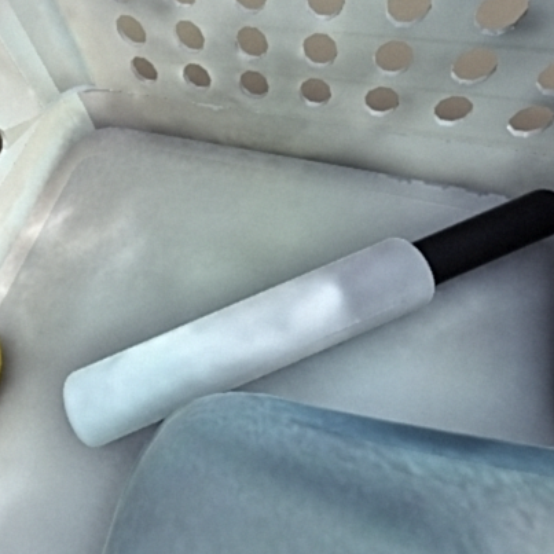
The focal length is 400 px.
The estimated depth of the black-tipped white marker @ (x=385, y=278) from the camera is 7.9 cm.
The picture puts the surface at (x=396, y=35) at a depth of 7.7 cm.
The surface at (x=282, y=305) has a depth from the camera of 7.6 cm.
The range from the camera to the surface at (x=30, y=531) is 7.1 cm.
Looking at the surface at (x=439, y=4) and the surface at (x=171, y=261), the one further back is the surface at (x=171, y=261).
